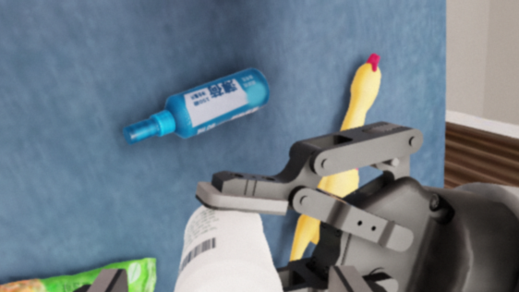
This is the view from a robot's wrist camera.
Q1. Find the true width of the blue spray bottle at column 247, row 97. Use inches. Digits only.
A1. 1.7

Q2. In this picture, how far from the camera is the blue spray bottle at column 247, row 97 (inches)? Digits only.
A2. 19.2

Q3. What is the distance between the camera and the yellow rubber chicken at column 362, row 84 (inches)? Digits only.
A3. 23.8

